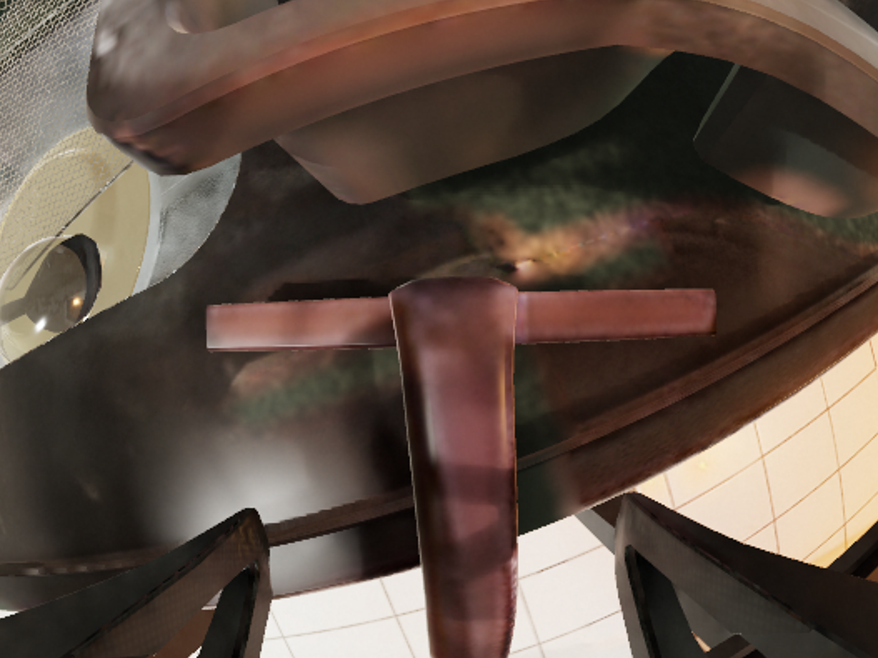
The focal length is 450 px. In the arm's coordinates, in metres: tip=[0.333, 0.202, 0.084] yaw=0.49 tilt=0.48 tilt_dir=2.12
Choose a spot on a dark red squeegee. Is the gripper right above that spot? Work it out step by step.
Dark red squeegee: at (473, 430)
Spot straight below the gripper: (440, 518)
Offset right in the image ≈ 0.009 m
Offset up in the image ≈ 0.023 m
Image right, in the arm's axes = (cos(yaw), sin(yaw)) = (cos(0.49), sin(0.49)) = (0.882, 0.471)
Image up, in the arm's axes = (-sin(yaw), cos(yaw)) = (-0.471, 0.882)
Move = offset right × image right + offset up × image up = 0.009 × (0.882, 0.471) + 0.023 × (-0.471, 0.882) = (-0.003, 0.025) m
New position = tip + move = (0.333, 0.202) + (-0.003, 0.025) = (0.330, 0.227) m
Distance to move = √((-0.003)² + 0.025²) = 0.025 m
Lined up (within 0.02 m)? 0.025 ≥ 0.02, so no
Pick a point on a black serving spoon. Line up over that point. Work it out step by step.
Black serving spoon: at (77, 245)
Spot straight below the gripper: (440, 518)
Offset right in the image ≈ -0.239 m
Offset up in the image ≈ 0.131 m
Image right, in the arm's axes = (cos(yaw), sin(yaw)) = (cos(0.49), sin(0.49)) = (0.882, 0.471)
Image up, in the arm's axes = (-sin(yaw), cos(yaw)) = (-0.471, 0.882)
Move = offset right × image right + offset up × image up = -0.239 × (0.882, 0.471) + 0.131 × (-0.471, 0.882) = (-0.272, 0.003) m
New position = tip + move = (0.333, 0.202) + (-0.272, 0.003) = (0.061, 0.205) m
Distance to move = √((-0.272)² + 0.003²) = 0.272 m
Lined up already (within 0.02 m)? 0.272 ≥ 0.02, so no
